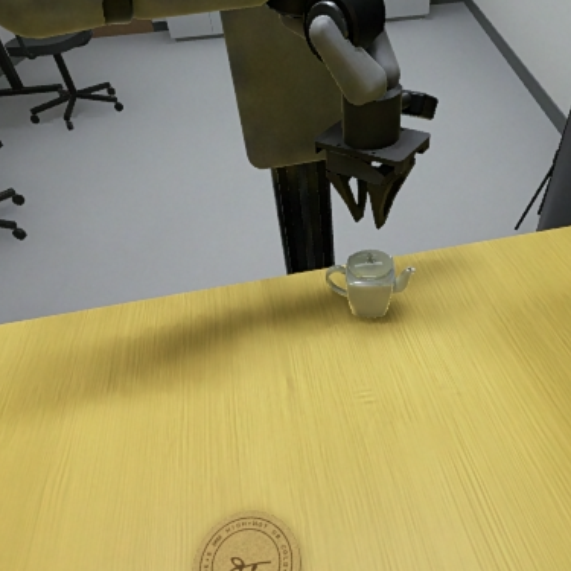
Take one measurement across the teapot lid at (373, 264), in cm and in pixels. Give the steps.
Actual size ≈ 5.6 cm
Edges: (347, 264), (392, 264)
Size in the image = 392 - 347 = 45 px
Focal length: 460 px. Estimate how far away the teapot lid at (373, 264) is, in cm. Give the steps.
Distance = focal length * actual size / size in the image = 460 * 5.6 / 45 = 57.2 cm
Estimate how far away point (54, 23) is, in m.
0.339
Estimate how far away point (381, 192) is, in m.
0.464
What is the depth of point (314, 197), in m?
0.850
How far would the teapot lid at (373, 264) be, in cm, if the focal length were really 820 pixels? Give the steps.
Distance = focal length * actual size / size in the image = 820 * 5.6 / 45 = 102.0 cm
